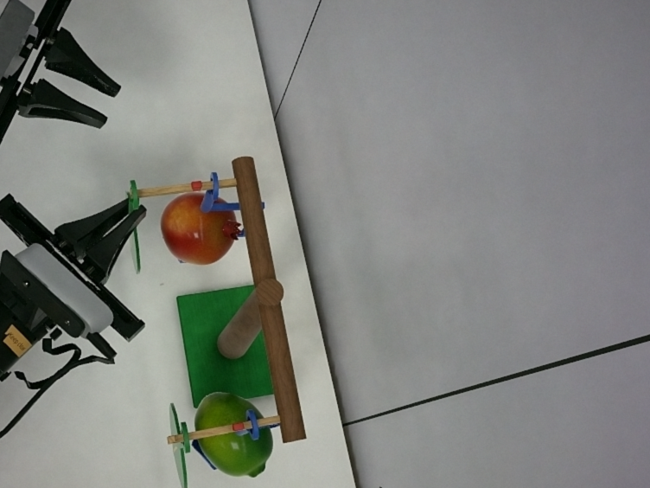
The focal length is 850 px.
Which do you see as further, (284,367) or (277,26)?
(277,26)

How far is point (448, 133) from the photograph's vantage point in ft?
1.992

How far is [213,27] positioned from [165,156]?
18.9 cm

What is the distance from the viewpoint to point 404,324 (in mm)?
761

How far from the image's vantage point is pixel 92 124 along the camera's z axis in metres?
0.797

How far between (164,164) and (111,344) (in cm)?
22.5

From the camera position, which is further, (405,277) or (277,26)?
(277,26)

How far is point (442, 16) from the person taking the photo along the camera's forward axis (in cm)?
58.3

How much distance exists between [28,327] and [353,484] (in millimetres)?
440

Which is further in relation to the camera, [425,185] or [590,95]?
[425,185]

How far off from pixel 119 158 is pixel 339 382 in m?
0.374

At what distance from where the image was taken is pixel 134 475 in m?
0.916

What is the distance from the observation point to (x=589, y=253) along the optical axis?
0.464 meters

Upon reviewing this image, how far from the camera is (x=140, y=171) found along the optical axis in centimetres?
101.1

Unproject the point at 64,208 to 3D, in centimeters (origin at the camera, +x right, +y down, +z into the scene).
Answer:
(-30.2, -4.1, 97.8)

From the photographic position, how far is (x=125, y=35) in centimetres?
105.4

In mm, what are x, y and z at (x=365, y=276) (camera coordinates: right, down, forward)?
(40, 33, 847)

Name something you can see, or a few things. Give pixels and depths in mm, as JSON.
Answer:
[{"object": "tree", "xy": [222, 351], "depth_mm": 952}, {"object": "leaf", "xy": [182, 478], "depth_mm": 765}, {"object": "blue hanging holder", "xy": [209, 203], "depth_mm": 782}]
